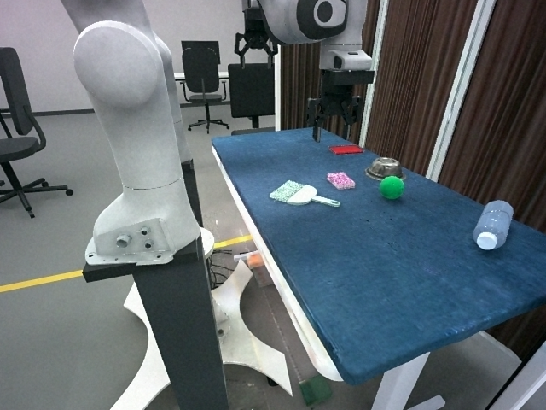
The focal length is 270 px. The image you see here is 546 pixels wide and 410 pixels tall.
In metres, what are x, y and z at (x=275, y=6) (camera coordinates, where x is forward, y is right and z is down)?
(0.553, 0.006, -0.405)

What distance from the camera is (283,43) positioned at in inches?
24.31

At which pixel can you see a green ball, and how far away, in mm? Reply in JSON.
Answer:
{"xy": [394, 184], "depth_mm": 737}

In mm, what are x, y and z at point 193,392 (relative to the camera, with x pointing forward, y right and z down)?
(791, -233, 547)

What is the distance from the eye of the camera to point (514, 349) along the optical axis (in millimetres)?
992

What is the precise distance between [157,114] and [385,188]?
23.58 inches

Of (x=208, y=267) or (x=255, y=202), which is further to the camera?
(x=208, y=267)

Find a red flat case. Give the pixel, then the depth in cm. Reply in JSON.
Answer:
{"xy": [356, 149], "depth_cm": 113.4}

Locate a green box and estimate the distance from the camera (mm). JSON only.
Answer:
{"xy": [319, 392], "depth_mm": 968}

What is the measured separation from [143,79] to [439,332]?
55.2 cm

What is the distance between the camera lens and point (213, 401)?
2.773ft

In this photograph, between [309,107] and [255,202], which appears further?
[255,202]

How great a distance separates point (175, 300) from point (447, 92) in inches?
42.96

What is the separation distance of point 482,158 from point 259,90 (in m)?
1.693

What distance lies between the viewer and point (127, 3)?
0.403 metres

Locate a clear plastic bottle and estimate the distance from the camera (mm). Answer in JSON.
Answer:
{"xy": [490, 223], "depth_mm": 569}

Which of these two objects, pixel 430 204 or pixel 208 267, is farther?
pixel 208 267

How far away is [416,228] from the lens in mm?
649

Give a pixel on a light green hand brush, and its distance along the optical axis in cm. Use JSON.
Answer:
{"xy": [289, 186], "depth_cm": 83.0}

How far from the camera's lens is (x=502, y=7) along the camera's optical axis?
30.28 inches

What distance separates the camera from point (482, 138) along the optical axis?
89.4cm

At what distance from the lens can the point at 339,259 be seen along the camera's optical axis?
555 mm
